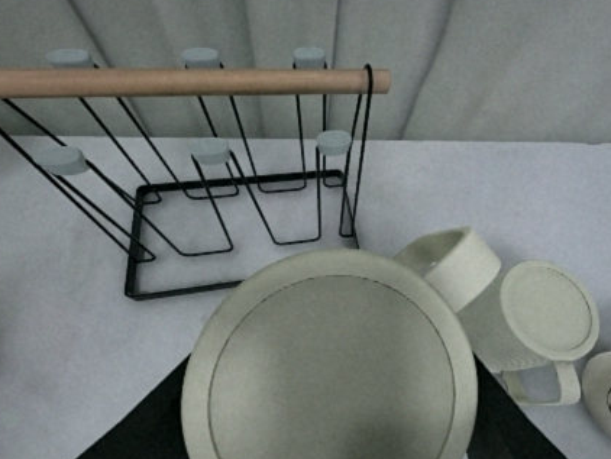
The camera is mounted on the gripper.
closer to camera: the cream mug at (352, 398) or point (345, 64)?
The cream mug at (352, 398)
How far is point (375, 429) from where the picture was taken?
7.5 centimeters
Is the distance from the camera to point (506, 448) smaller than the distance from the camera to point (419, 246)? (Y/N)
Y
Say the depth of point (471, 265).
7.7 centimeters
